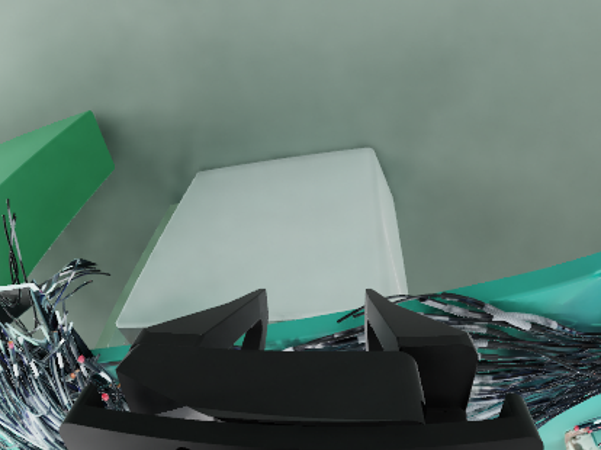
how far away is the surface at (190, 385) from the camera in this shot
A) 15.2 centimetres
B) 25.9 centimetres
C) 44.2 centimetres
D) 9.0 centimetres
D
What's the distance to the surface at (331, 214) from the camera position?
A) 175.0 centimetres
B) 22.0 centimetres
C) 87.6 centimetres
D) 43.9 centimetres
C
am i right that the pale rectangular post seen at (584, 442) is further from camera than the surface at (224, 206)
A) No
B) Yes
A
